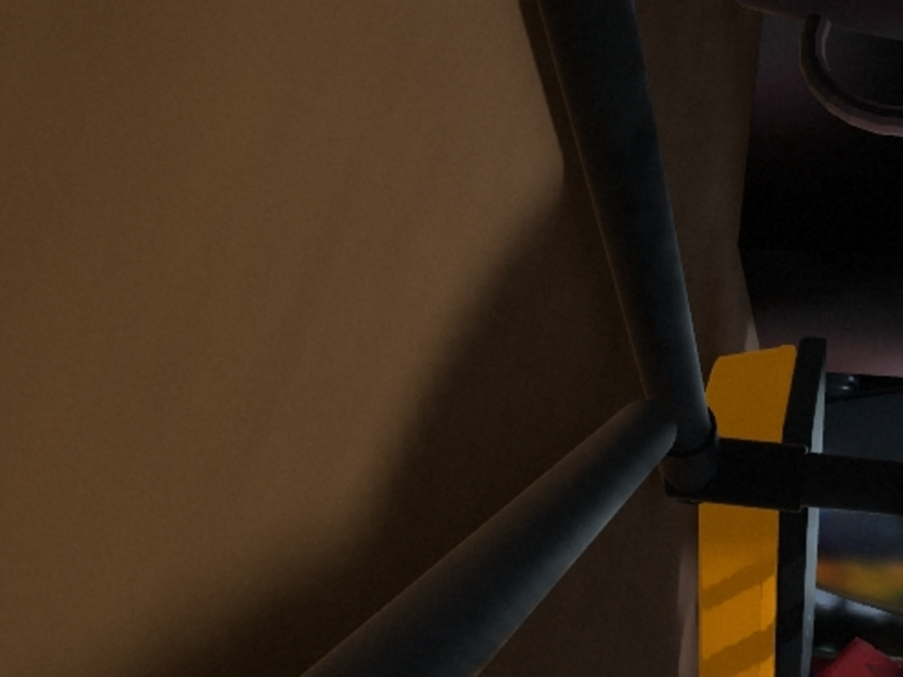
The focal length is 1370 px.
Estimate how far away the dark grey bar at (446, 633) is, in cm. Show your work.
Real size ~ 1.3 cm
Opposite edges: (408, 587), (479, 673)
Size in the image = sqrt((479 - 408)**2 + (673 - 587)**2) = 112 px
Depth = focal length * real size / size in the image = 1370 * 1.3 / 112 = 15.9 cm
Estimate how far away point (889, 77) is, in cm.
51.9
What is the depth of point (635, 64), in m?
0.220
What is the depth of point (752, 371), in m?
0.455
